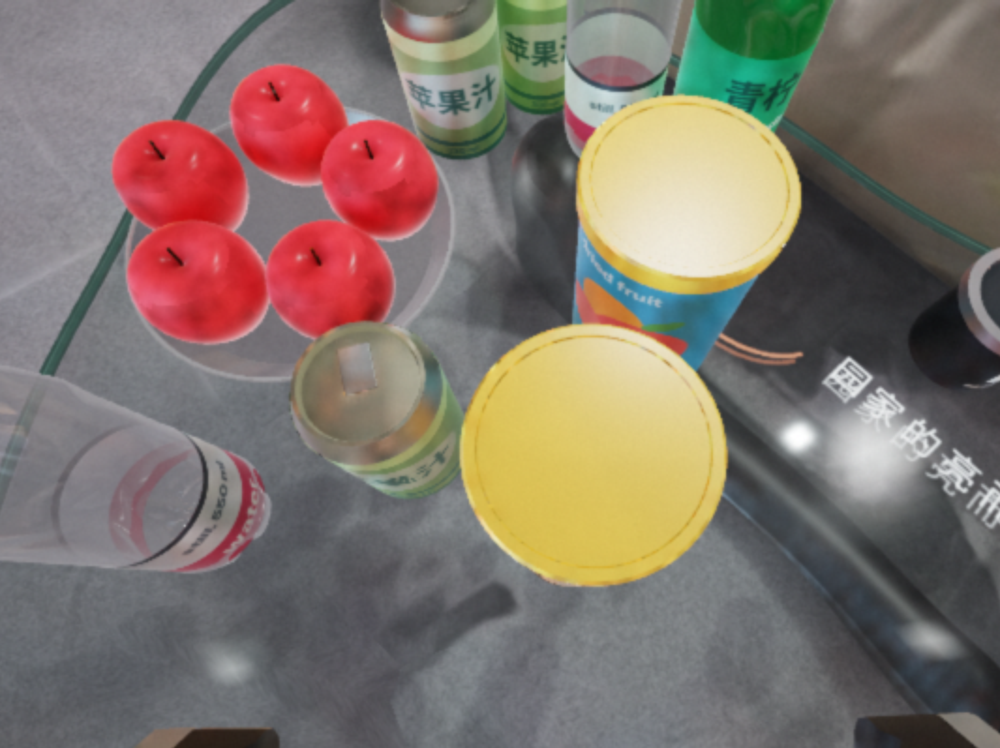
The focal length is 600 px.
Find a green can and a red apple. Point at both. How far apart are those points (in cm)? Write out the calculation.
Green can: at (378, 381), depth ≈ 25.6 cm
Red apple: at (274, 117), depth ≈ 35.4 cm
Difference in the image plane ≈ 18.1 cm
Depth difference = 35.4 - 25.6 = 9.8 cm
Total distance = √(difference in the image plane² + depth difference²) = √(18.1² + 9.8²) = 20.6 cm
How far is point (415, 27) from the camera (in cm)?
33.0
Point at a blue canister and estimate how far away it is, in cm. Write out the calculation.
Pixel: (693, 257)
Edge pixels: (576, 185), (772, 260)
Span in pixels = √((772 - 576)² + (260 - 185)²) = 210 px
True span ≈ 6.4 cm
Depth = focal length × true span / span in pixels = 600 × 6.4 / 210 = 18.3 cm
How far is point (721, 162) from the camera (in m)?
0.19
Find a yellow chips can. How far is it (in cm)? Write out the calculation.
Pixel: (608, 490)
Edge pixels: (459, 455), (725, 455)
Span in pixels = 725 - 459 = 266 px
True span ≈ 7.0 cm
Depth = focal length × true span / span in pixels = 600 × 7.0 / 266 = 15.8 cm
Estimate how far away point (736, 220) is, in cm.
18.4
